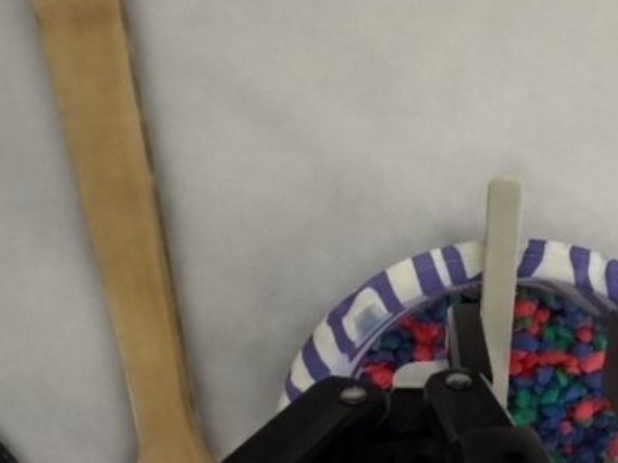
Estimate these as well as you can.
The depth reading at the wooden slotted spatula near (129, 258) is 25 centimeters.
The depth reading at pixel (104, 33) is 23 centimeters.
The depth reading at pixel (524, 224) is 23 centimeters.
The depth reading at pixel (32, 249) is 26 centimeters.
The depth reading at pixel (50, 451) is 28 centimeters.
